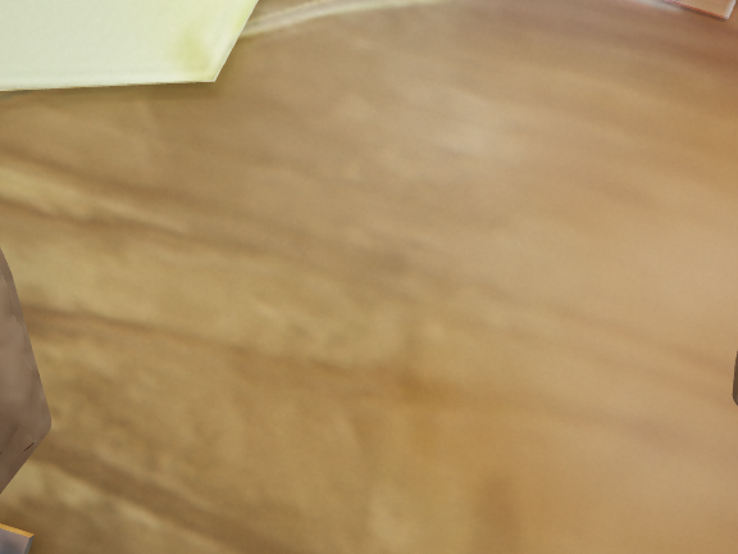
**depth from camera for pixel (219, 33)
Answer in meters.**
About 0.147 m.

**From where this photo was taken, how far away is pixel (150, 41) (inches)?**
I'd say 5.8 in.

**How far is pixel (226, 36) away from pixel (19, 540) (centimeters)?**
Best guess: 11.6 cm.

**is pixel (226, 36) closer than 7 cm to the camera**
No.

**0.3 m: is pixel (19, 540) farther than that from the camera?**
No.

